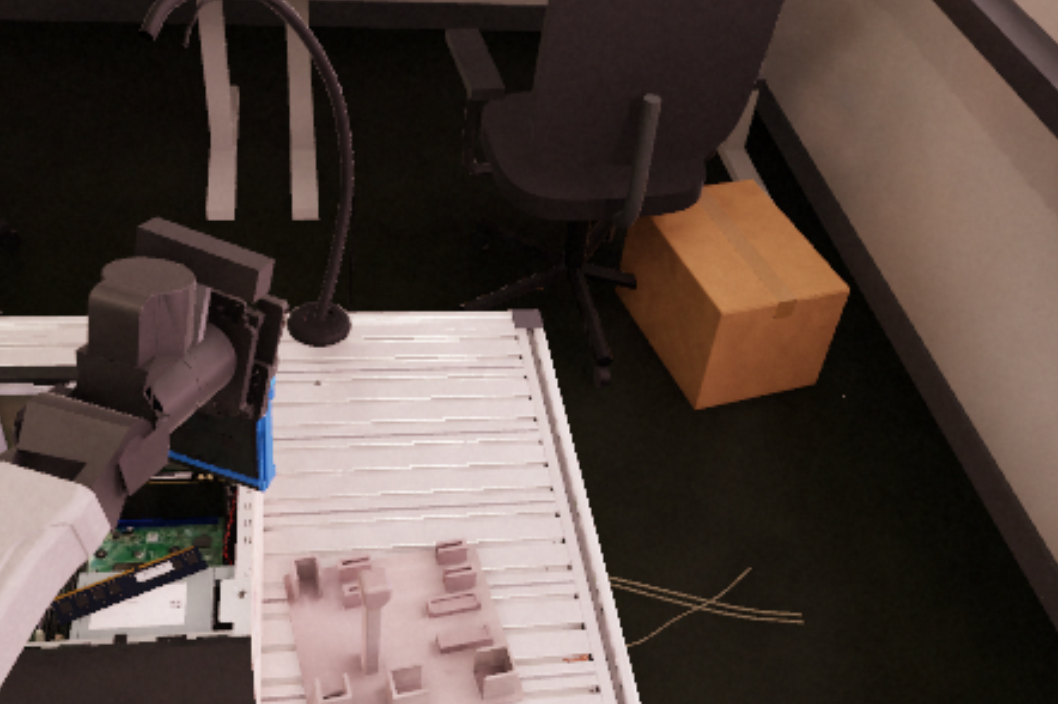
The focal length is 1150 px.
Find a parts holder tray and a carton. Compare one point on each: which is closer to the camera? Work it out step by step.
Parts holder tray: at (348, 618), depth ~ 122.0 cm
Carton: at (745, 329), depth ~ 256.9 cm
Comparison: 122.0 < 256.9
Answer: parts holder tray
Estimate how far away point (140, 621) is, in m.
1.01
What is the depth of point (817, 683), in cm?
219.4
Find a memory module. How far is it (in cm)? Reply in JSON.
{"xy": [116, 592], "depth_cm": 102.2}
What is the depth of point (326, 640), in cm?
119.8
